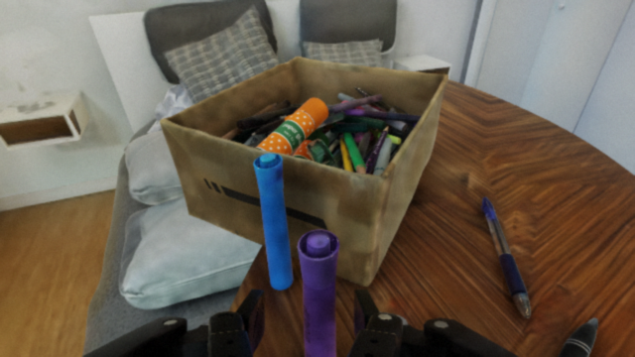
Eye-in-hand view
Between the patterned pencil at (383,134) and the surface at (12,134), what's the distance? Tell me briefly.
Close to 191.7 centimetres.

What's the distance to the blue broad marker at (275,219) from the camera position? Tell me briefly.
About 21.6 centimetres from the camera.

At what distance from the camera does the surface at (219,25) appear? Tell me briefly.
Approximately 172.7 centimetres.

